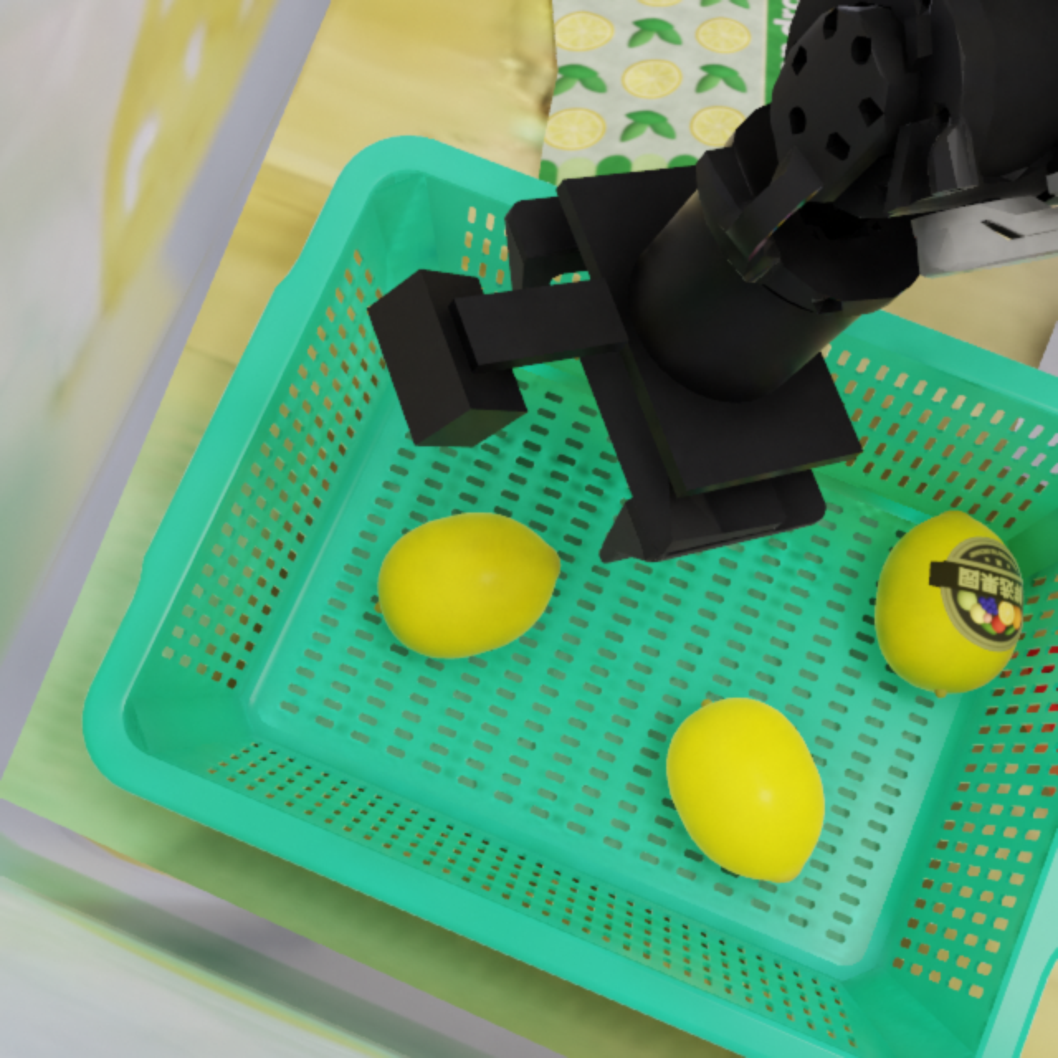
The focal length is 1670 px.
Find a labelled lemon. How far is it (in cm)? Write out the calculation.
Location: (949, 615)
Edge pixels: (948, 511), (948, 693)
Span in the image = 693 - 511 = 182 px
Actual span: about 7.3 cm
Depth = focal length * actual span / span in the image = 1670 * 7.3 / 182 = 67.0 cm
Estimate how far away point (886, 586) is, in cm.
66.2
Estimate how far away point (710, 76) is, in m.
0.743
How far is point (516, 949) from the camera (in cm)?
57.2
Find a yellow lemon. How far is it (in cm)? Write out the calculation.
Location: (509, 579)
Edge pixels: (376, 585), (555, 585)
Span in the image = 555 - 376 = 179 px
Actual span: about 7.1 cm
Depth = focal length * actual span / span in the image = 1670 * 7.1 / 179 = 66.2 cm
